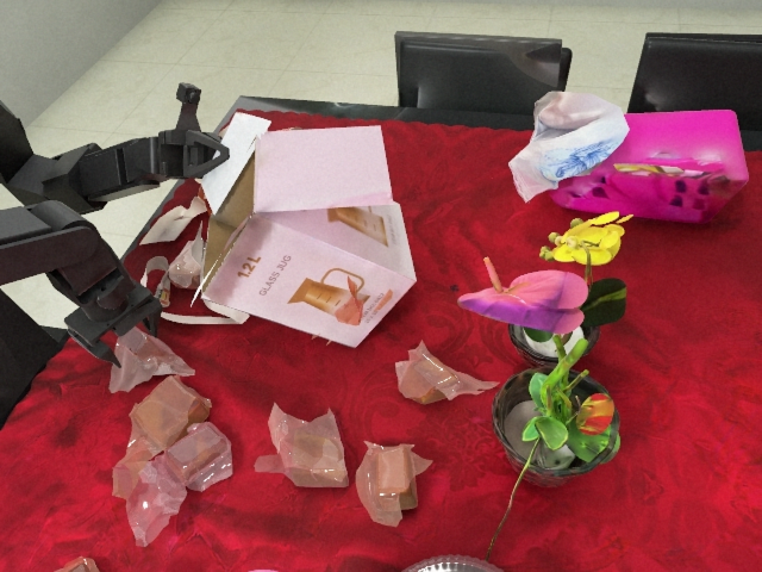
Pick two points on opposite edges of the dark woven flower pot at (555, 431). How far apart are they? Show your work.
True size ≈ 13.3 cm
Edge pixels: (491, 408), (609, 395)
Size in pixels = √((609 - 491)² + (408 - 395)²) = 119 px
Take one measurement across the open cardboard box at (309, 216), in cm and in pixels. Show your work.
True size ≈ 27.7 cm
Edge pixels: (299, 329), (318, 128)
Size in pixels = √((318 - 299)² + (329 - 128)²) = 202 px
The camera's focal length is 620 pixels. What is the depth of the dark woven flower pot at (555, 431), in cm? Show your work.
Distance = focal length × true size / size in pixels = 620 × 13.3 / 119 = 69.3 cm
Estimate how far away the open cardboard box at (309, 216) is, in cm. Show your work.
Distance = focal length × true size / size in pixels = 620 × 27.7 / 202 = 85.0 cm
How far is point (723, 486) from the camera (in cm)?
74.6
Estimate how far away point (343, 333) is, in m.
0.90
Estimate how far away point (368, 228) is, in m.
0.85
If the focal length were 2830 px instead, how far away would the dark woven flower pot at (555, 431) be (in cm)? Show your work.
Distance = focal length × true size / size in pixels = 2830 × 13.3 / 119 = 316.3 cm
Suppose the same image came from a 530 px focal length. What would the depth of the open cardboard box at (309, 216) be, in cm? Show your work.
Distance = focal length × true size / size in pixels = 530 × 27.7 / 202 = 72.7 cm
